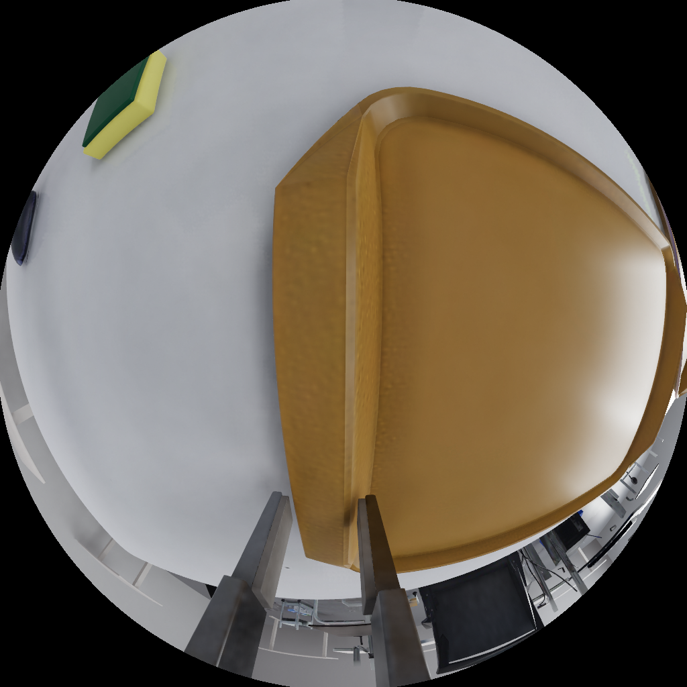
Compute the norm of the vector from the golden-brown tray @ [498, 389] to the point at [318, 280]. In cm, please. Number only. 10.4
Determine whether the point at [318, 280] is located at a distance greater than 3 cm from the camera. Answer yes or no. Yes.
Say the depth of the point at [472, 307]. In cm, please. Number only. 9.5
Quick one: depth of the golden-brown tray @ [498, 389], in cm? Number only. 10.3
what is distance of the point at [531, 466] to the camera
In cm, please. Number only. 11.7
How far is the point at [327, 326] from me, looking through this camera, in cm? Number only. 6.6
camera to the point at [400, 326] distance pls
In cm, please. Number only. 9.7
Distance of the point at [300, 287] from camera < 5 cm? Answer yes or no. No.
